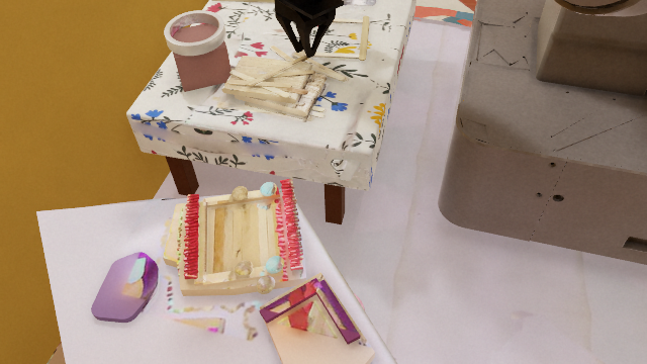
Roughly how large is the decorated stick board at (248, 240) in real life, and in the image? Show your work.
Real size ≈ 15.0 cm
Opposite edges: (163, 253), (301, 232)
Apparent size = √((301 − 163)² + (253 − 232)²) = 140 px
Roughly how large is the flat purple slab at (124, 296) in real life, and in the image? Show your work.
Real size ≈ 7.9 cm
Opposite edges: (112, 321), (146, 253)
Apparent size = √((146 − 112)² + (321 − 253)²) = 76 px
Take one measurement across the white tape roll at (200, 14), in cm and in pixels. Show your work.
Real size ≈ 9.3 cm
Opposite edges: (165, 38), (225, 27)
Apparent size = √((225 − 165)² + (38 − 27)²) = 61 px
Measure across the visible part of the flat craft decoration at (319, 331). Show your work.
Real size ≈ 7.7 cm
Opposite edges: (278, 355), (349, 315)
Apparent size = √((349 − 278)² + (355 − 315)²) = 81 px
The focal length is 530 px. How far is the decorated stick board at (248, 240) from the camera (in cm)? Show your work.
Distance = focal length × real size ÷ apparent size = 530 × 15.0 ÷ 140 = 56.8 cm
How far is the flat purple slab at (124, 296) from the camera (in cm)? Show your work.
Distance = focal length × real size ÷ apparent size = 530 × 7.9 ÷ 76 = 55.1 cm
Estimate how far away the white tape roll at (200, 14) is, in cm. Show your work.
Distance = focal length × real size ÷ apparent size = 530 × 9.3 ÷ 61 = 80.8 cm
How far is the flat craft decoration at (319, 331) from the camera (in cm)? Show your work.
Distance = focal length × real size ÷ apparent size = 530 × 7.7 ÷ 81 = 50.4 cm
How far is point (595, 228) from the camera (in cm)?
77.7
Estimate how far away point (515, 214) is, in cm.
80.5
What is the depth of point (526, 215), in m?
0.800
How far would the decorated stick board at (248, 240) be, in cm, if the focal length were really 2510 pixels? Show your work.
Distance = focal length × real size ÷ apparent size = 2510 × 15.0 ÷ 140 = 268.9 cm
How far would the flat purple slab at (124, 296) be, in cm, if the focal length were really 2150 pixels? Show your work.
Distance = focal length × real size ÷ apparent size = 2150 × 7.9 ÷ 76 = 223.5 cm
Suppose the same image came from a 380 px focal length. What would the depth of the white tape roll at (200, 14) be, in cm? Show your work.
Distance = focal length × real size ÷ apparent size = 380 × 9.3 ÷ 61 = 57.9 cm
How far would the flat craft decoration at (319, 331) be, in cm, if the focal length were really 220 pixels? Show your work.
Distance = focal length × real size ÷ apparent size = 220 × 7.7 ÷ 81 = 20.9 cm
